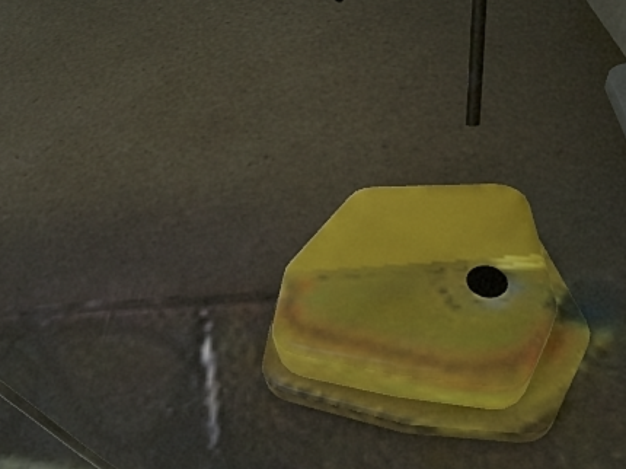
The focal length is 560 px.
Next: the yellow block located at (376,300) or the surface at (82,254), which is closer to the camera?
The yellow block located at (376,300)
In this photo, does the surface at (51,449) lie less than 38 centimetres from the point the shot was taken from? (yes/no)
No
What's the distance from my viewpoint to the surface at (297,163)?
74.3 centimetres
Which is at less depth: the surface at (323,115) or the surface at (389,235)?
The surface at (389,235)
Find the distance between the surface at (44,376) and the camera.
57.7 centimetres
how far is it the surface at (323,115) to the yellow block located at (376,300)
37.5 centimetres
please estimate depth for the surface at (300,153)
75.6 centimetres
